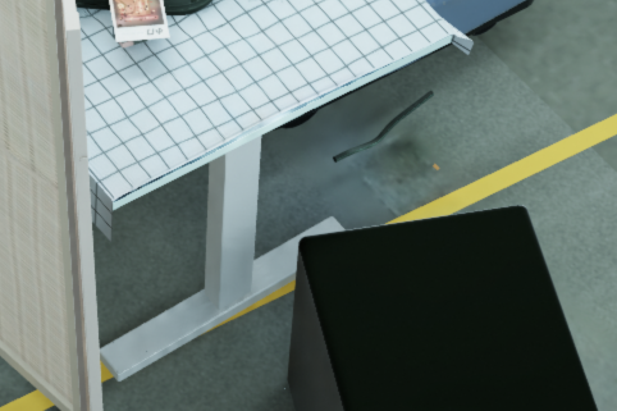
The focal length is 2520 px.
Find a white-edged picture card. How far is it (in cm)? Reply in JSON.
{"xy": [144, 13], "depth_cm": 423.6}
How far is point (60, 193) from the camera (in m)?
4.11
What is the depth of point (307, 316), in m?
4.44
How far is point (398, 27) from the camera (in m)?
4.35
